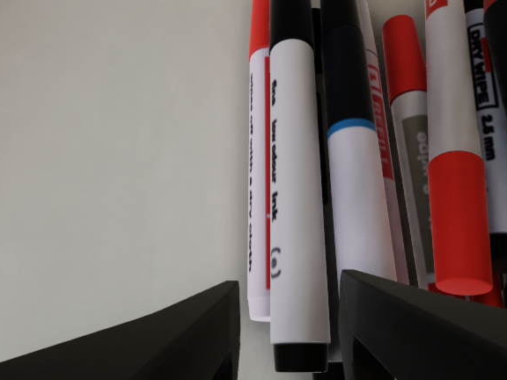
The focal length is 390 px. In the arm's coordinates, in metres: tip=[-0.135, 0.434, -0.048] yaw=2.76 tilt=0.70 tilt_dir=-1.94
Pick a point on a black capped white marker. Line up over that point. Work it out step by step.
Black capped white marker: pixel (297, 223)
Where the gripper would land: (287, 316)
Gap right in the picture ≈ 0.003 m
Gap up in the picture ≈ 0.025 m
Picture right, in the arm's axes = (cos(yaw), sin(yaw)) = (cos(2.76), sin(2.76)) = (-0.928, 0.372)
Picture up, in the arm's axes = (-sin(yaw), cos(yaw)) = (-0.372, -0.928)
Move = gap right · picture right + gap up · picture up = 0.003 · (-0.928, 0.372) + 0.025 · (-0.372, -0.928) = (-0.012, -0.022) m
New position = tip + move = (-0.135, 0.434) + (-0.012, -0.022) = (-0.147, 0.412) m
Length of the move = √((-0.012)² + (-0.022)²) = 0.025 m
Lined up already (within 0.02 m)? 0.025 ≥ 0.02, so no
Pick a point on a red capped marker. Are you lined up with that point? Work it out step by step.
Red capped marker: pixel (445, 124)
Where the gripper would land: (287, 316)
Gap right in the picture ≈ 0.049 m
Gap up in the picture ≈ 0.057 m
Picture right, in the arm's axes = (cos(yaw), sin(yaw)) = (cos(2.76), sin(2.76)) = (-0.928, 0.372)
Picture up, in the arm's axes = (-sin(yaw), cos(yaw)) = (-0.372, -0.928)
Move = gap right · picture right + gap up · picture up = 0.049 · (-0.928, 0.372) + 0.057 · (-0.372, -0.928) = (-0.067, -0.035) m
New position = tip + move = (-0.135, 0.434) + (-0.067, -0.035) = (-0.202, 0.399) m
Length of the move = √((-0.067)² + (-0.035)²) = 0.076 m
Lined up (within 0.02 m)? 0.076 ≥ 0.02, so no
